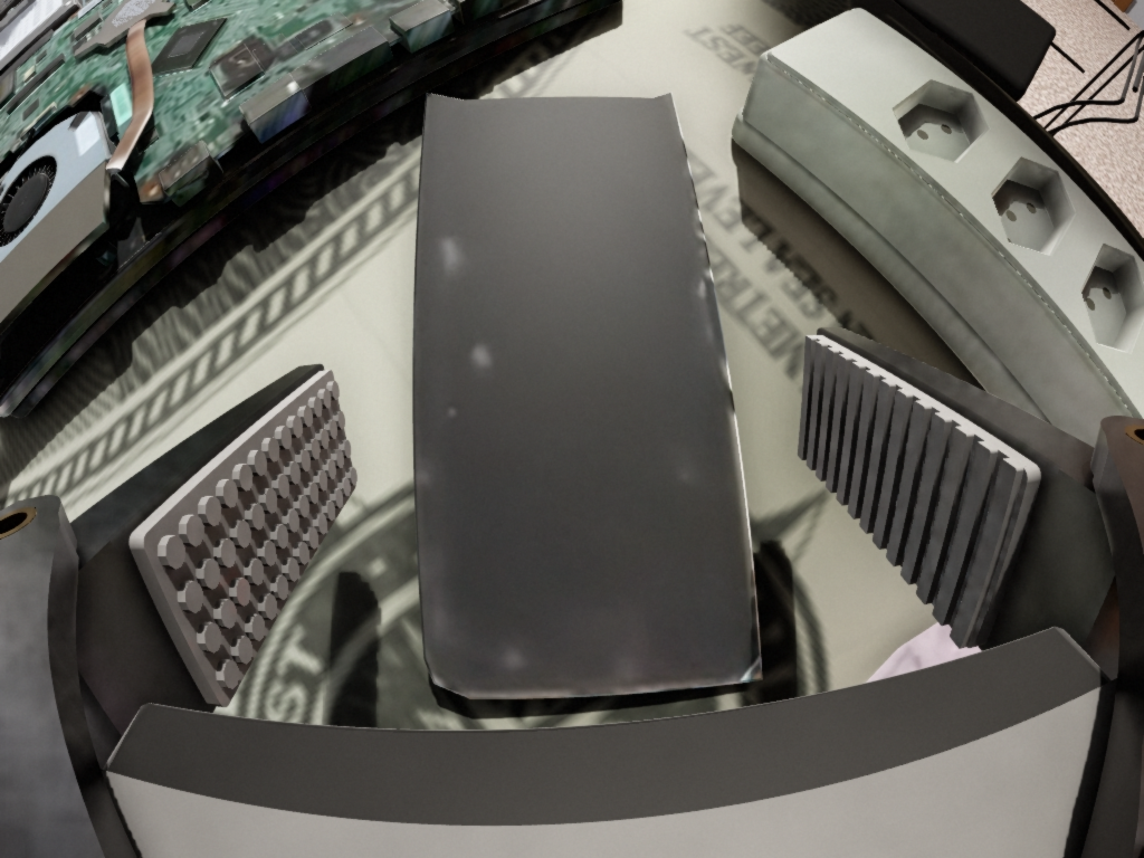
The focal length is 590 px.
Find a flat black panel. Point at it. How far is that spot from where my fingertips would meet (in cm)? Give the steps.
Where the fingertips would meet: pixel (573, 391), depth ~ 10.5 cm
Flat black panel: pixel (535, 465), depth ~ 11.6 cm
Forward = object depth - fingertip depth = 11.6 - 10.5 = 1.1 cm
Right of the fingertips ~ -0.8 cm
Down from the fingertips ~ 1.4 cm
Straight-line distance = sqrt(forward**2 + right**2 + down**2) = sqrt(1.1**2 + (-0.8)**2 + 1.4**2) = 2.0 cm
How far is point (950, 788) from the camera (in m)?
0.017
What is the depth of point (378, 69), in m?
0.135
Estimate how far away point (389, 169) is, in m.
0.142
